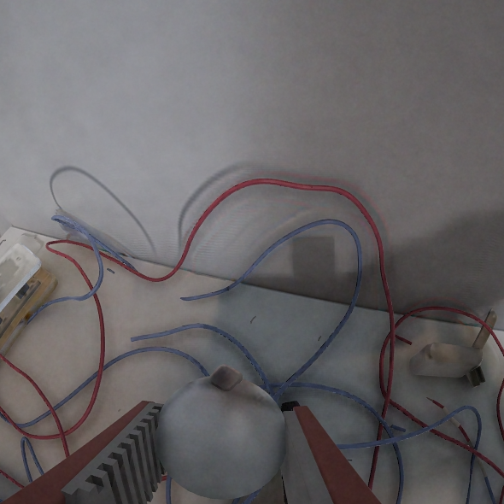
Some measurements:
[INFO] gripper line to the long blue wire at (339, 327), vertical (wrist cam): up: 18 mm
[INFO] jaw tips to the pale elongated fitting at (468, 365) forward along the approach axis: 81 mm
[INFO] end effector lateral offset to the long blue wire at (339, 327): right: 64 mm
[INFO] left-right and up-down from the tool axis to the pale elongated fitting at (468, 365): right: 171 mm, then down: 20 mm
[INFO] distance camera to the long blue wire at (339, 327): 154 mm
